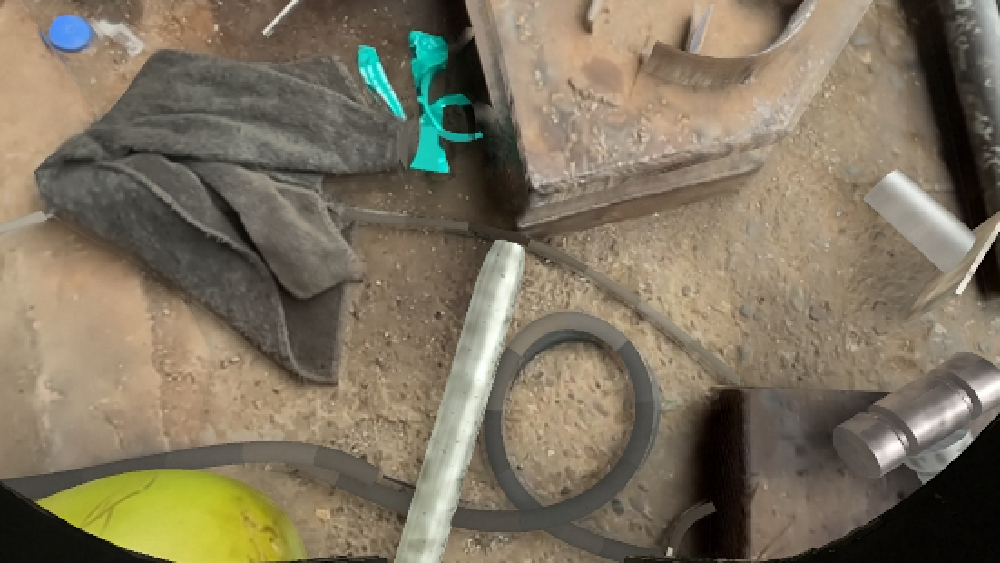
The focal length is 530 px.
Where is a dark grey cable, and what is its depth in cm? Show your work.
Location: (527, 516)
Edges: (557, 539), (604, 319)
Span in the image = √((604 − 557)² + (539 − 319)²) = 225 px
Actual span ≈ 16.7 cm
Depth = focal length × actual span ÷ span in the image = 530 × 16.7 ÷ 225 = 39.3 cm
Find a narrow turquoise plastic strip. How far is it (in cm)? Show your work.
Location: (385, 91)
Edges: (359, 45), (394, 117)
Span in the image = √((394 − 359)² + (117 − 45)²) = 80 px
Actual span ≈ 6.3 cm
Depth = focal length × actual span ÷ span in the image = 530 × 6.3 ÷ 80 = 41.7 cm
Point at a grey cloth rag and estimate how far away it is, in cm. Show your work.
Location: (220, 197)
Edges: (121, 97), (366, 265)
Span in the image = √((366 − 121)² + (265 − 97)²) = 297 px
Actual span ≈ 21.2 cm
Depth = focal length × actual span ÷ span in the image = 530 × 21.2 ÷ 297 = 37.8 cm
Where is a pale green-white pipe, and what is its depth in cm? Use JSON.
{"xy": [460, 442], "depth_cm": 37.8}
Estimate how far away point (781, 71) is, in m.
0.35
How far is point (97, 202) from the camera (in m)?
0.37
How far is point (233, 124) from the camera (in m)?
0.39
